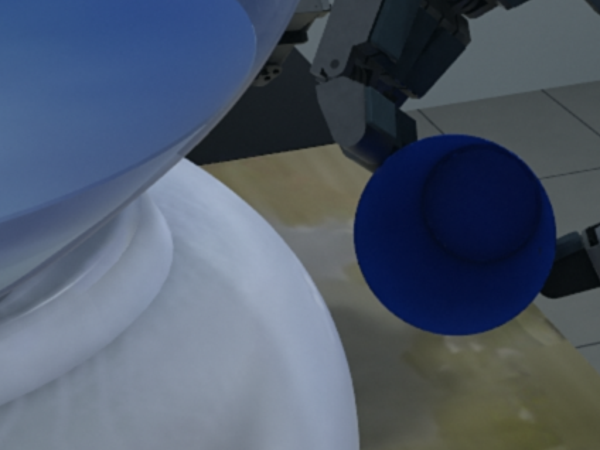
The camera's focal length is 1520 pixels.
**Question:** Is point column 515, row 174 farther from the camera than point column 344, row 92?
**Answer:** Yes.

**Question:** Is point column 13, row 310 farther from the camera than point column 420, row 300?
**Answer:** No.

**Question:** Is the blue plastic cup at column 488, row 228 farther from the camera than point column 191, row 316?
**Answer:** Yes.

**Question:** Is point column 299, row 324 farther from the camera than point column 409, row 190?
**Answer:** No.

